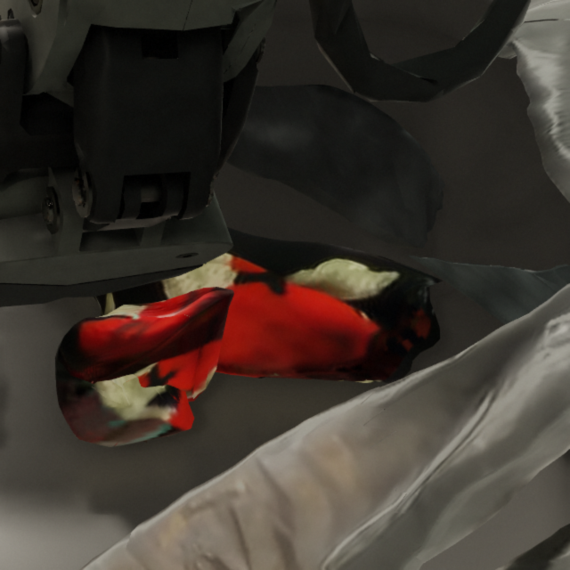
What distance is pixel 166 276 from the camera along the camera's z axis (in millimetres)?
341

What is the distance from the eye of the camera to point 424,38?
0.537 metres

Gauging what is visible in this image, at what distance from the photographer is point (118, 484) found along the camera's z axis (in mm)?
433

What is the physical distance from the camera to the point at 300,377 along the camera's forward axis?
435 millimetres

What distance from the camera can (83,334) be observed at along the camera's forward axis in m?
0.411

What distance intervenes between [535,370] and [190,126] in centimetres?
7.3

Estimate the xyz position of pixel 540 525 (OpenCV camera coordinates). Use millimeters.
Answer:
(70, 66, 438)

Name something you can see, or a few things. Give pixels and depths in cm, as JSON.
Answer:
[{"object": "small patterned fabric scrap", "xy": [99, 378], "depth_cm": 40.4}, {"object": "dark grey fabric scrap", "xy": [312, 159], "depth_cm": 46.4}]

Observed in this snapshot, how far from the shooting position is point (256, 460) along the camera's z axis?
9.99 inches

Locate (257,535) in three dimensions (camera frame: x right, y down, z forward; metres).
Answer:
(-0.004, 0.039, 0.251)

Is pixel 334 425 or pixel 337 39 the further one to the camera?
pixel 334 425

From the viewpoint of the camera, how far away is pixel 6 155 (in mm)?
280

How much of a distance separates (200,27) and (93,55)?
0.019 m

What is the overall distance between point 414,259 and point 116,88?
21.9cm

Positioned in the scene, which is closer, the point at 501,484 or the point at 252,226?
the point at 501,484

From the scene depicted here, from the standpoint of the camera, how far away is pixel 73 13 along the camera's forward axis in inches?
9.84

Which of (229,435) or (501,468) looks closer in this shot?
(501,468)

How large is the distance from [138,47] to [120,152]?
0.017 meters
